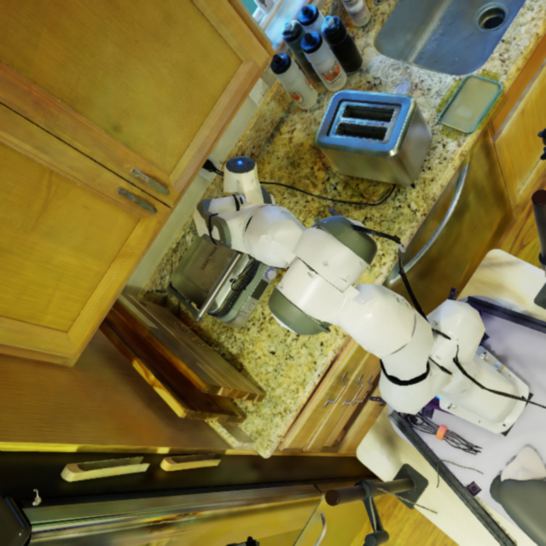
Relative to the camera, the shallow rectangular container near (479,108) sits at a depth of 1.53 metres.
The silver toaster near (386,127) and the spot at (455,159) are 0.24 metres apart.
The distance between the camera and the silver toaster near (386,127) comes out to 1.45 metres.
Relative to the camera, the white bottle near (307,95) sits at a depth of 1.76 metres.
